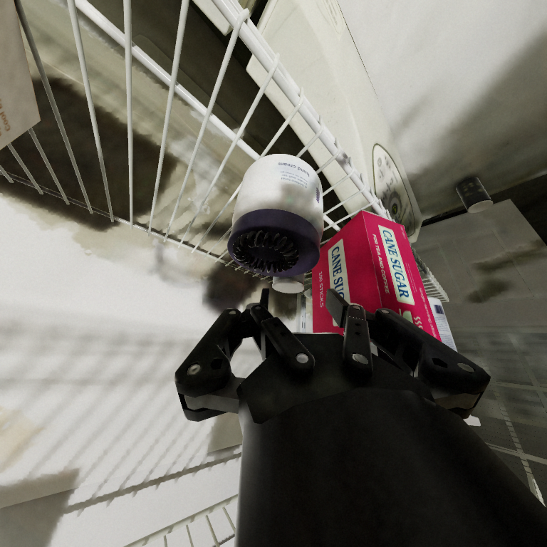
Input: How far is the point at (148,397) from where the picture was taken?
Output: It's 0.255 metres away.
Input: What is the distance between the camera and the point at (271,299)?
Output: About 0.472 metres.
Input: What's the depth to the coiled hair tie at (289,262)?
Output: About 0.130 metres.
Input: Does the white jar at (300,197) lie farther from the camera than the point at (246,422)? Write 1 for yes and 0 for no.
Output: 1
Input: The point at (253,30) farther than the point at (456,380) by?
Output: Just about 0.033 metres.
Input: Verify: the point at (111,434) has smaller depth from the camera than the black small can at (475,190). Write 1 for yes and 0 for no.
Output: 1
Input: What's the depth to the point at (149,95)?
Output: Depth: 0.404 metres.
